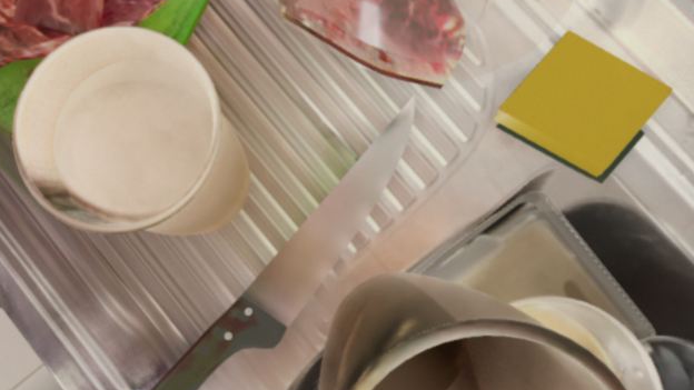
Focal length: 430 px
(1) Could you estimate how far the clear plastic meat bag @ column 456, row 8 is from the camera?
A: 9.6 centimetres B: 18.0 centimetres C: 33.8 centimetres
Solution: C
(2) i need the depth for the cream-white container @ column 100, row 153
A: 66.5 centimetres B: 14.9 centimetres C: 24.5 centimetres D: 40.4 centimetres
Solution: C
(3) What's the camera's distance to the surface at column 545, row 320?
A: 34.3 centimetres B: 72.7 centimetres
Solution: A
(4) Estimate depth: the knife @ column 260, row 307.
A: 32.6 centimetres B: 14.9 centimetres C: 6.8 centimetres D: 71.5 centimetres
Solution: A
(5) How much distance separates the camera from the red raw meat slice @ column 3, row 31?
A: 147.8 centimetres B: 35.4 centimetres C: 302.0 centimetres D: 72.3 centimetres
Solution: B
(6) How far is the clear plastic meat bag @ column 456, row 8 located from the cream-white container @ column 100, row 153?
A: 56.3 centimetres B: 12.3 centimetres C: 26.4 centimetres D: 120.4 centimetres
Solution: C
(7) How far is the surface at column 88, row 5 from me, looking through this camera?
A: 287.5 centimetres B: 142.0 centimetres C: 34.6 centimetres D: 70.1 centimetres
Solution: C
